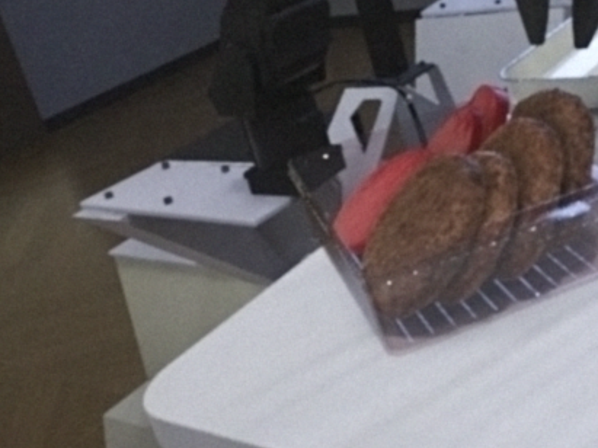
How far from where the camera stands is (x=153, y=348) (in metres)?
1.376

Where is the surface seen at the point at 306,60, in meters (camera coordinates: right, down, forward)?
(0.006, -0.131, 0.770)

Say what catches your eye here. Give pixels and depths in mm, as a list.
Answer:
- clear box (470, 290): 456 mm

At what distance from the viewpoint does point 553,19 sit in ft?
3.851

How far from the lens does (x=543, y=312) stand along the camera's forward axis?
46.2 centimetres

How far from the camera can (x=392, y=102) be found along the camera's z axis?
1041 mm

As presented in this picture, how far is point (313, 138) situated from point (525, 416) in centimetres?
43.4

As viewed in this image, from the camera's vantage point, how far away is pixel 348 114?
3.552ft

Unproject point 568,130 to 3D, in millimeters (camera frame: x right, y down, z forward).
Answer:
(134, -47, 467)

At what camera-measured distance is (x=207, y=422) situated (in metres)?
0.466

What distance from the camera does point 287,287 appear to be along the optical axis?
1.874 feet

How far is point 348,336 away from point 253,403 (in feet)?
0.200

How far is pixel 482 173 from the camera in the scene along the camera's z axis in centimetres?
47.3
